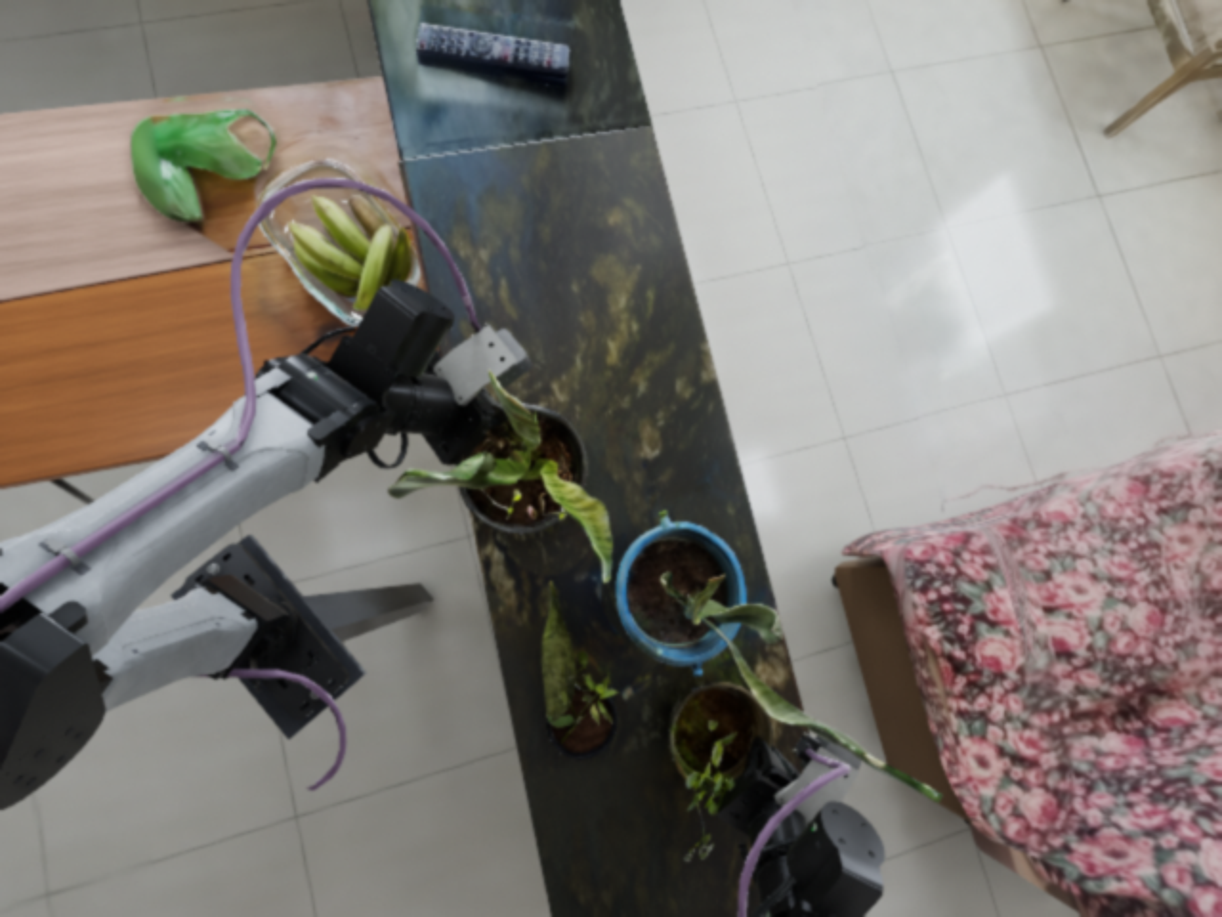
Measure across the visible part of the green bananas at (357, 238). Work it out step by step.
Actual span ≈ 13.8 cm
Edge pixels: (322, 282), (378, 213)
Apparent span = √((378 - 322)² + (282 - 213)²) = 89 px
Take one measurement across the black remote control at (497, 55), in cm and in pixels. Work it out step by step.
Actual span ≈ 20.0 cm
Edge pixels: (416, 43), (568, 66)
Apparent span = √((568 - 416)² + (66 - 43)²) = 154 px
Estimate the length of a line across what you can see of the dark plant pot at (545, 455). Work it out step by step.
Actual span ≈ 14.1 cm
Edge pixels: (500, 530), (549, 408)
Apparent span = √((549 - 500)² + (530 - 408)²) = 131 px
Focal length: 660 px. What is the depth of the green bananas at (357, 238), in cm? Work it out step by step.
Distance = focal length × actual span / apparent span = 660 × 13.8 / 89 = 102.3 cm
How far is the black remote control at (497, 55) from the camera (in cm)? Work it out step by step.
Distance = focal length × actual span / apparent span = 660 × 20.0 / 154 = 85.7 cm
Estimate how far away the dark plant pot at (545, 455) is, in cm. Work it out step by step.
Distance = focal length × actual span / apparent span = 660 × 14.1 / 131 = 71.0 cm
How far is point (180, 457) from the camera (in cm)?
40.0
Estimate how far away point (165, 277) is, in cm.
103.3
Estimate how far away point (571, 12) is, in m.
0.93
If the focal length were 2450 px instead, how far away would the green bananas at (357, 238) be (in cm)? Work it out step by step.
Distance = focal length × actual span / apparent span = 2450 × 13.8 / 89 = 379.9 cm
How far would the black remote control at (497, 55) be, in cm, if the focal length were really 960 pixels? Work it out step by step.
Distance = focal length × actual span / apparent span = 960 × 20.0 / 154 = 124.7 cm
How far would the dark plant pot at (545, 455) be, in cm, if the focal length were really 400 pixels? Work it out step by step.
Distance = focal length × actual span / apparent span = 400 × 14.1 / 131 = 43.1 cm
